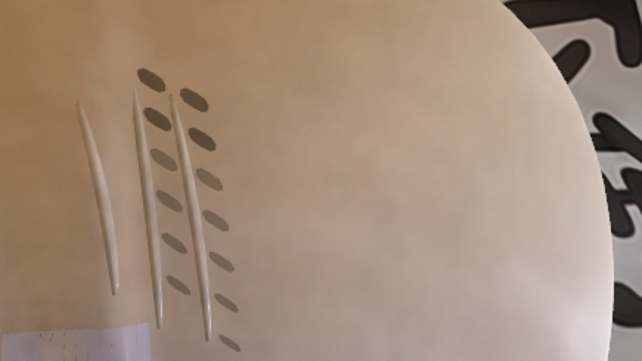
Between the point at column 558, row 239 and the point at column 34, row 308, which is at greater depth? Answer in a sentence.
The point at column 558, row 239 is deeper.
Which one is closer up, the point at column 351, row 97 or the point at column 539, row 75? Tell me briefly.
The point at column 351, row 97, it seems.
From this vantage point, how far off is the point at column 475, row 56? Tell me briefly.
Depth: 0.107 m.
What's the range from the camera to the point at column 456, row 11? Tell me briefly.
Somewhere near 0.114 m.
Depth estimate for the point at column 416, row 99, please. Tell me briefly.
0.095 m.
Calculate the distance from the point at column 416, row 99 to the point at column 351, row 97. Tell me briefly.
Straight line: 0.012 m.
